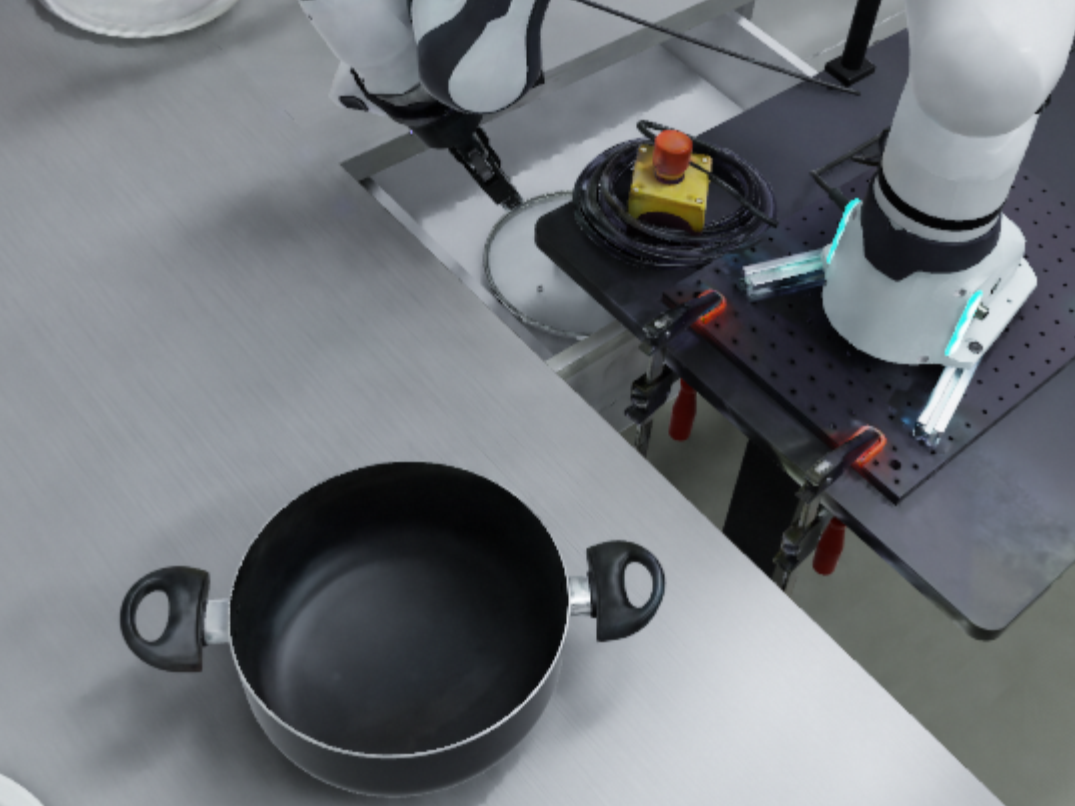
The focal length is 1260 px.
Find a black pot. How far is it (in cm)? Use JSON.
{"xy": [395, 601], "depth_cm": 102.7}
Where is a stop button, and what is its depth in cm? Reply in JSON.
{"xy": [661, 167], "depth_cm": 121.2}
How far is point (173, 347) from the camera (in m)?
1.158
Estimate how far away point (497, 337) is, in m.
1.215
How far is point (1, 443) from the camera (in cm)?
107.3
